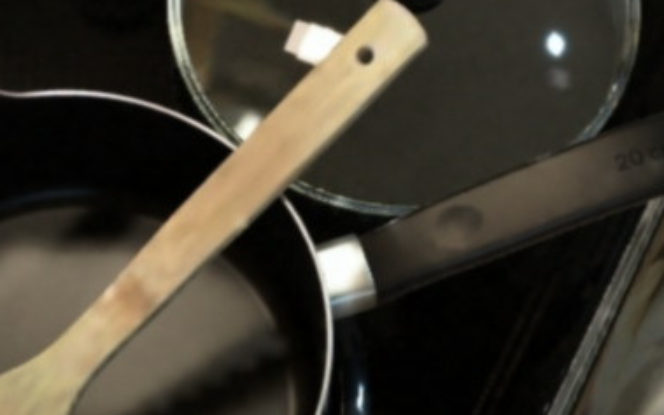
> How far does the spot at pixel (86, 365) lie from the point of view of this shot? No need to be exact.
84 centimetres
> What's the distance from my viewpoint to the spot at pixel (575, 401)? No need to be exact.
115 centimetres
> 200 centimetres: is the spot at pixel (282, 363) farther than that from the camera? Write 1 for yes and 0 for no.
0
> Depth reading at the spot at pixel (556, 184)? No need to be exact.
84 centimetres
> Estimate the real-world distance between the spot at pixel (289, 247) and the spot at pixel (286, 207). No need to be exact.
4 centimetres
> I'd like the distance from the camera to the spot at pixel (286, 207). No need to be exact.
83 centimetres
